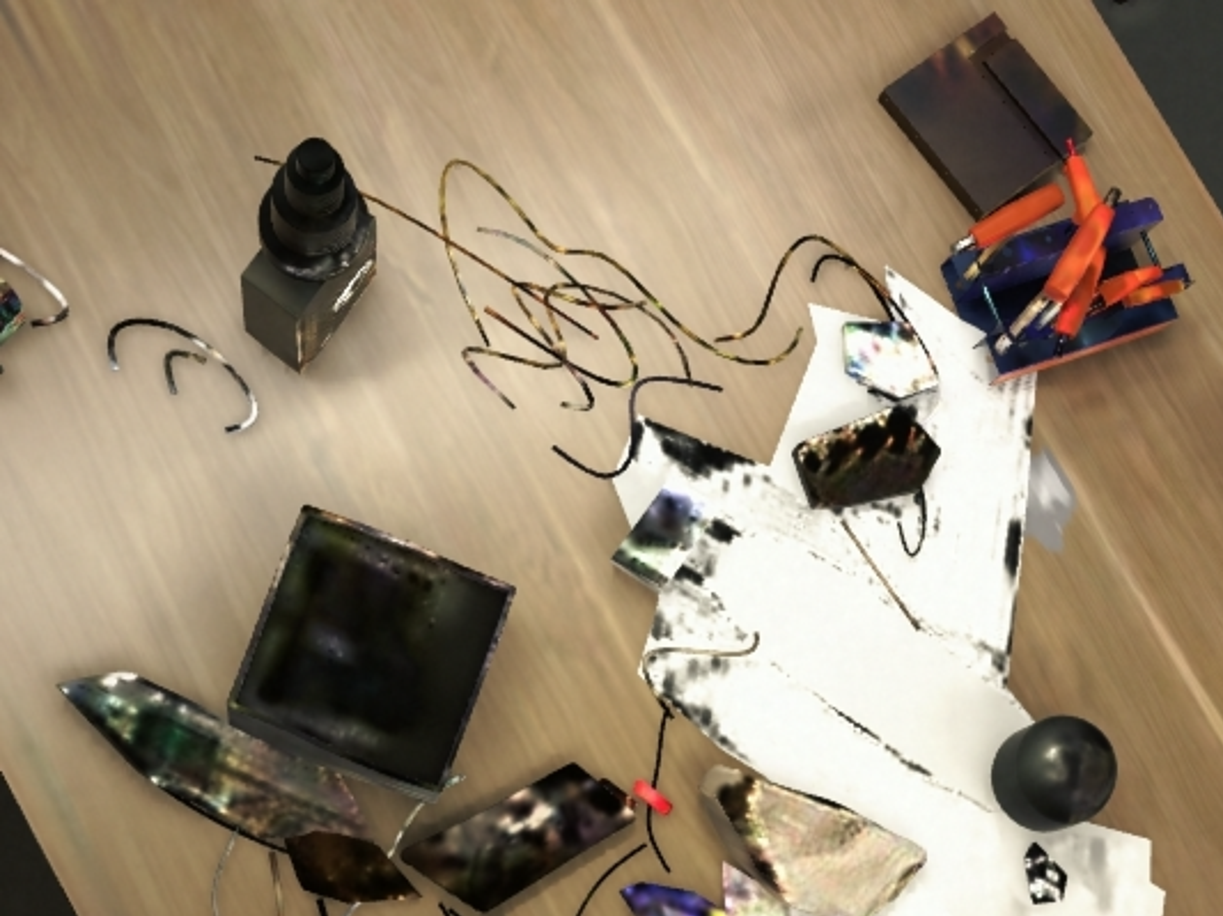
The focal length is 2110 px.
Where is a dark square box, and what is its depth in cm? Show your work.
Pixel: (329, 639)
Edge pixels: (326, 768), (411, 541)
Span in the image = √((411 - 326)² + (768 - 541)²) = 242 px
True span ≈ 19.4 cm
Distance from the camera = focal length × true span / span in the image = 2110 × 19.4 / 242 = 169.1 cm
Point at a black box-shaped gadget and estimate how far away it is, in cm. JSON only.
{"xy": [310, 196], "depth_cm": 157.7}
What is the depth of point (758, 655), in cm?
184.8
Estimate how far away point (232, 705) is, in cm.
165.0
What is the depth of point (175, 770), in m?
1.71
